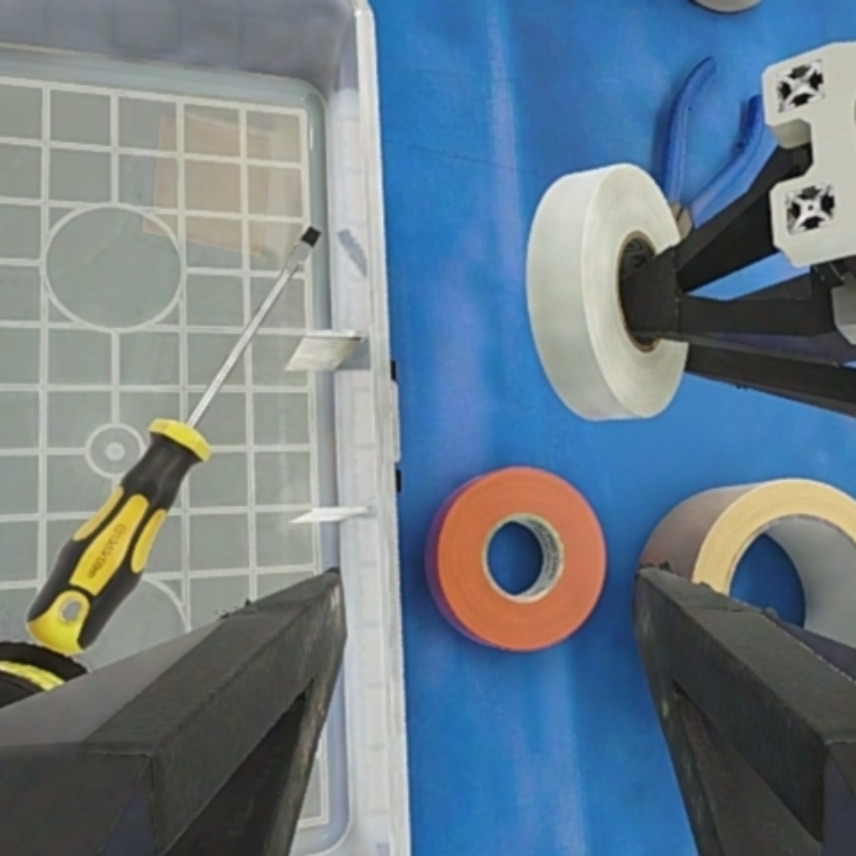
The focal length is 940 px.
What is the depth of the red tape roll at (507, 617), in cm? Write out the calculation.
Physical size ≈ 7.4 cm
Edge pixels: (514, 467), (514, 650)
Size in pixels = 650 − 467 = 183 px
Depth = focal length × physical size ÷ size in pixels = 940 × 7.4 ÷ 183 = 38.0 cm
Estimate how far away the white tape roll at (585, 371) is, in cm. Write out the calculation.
Physical size ≈ 6.9 cm
Edge pixels: (595, 169), (615, 418)
Size in pixels = √((615 − 595)² + (418 − 169)²) = 250 px
Depth = focal length × physical size ÷ size in pixels = 940 × 6.9 ÷ 250 = 25.9 cm
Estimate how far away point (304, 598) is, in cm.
13.9
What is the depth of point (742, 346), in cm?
25.4
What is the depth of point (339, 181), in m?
0.37
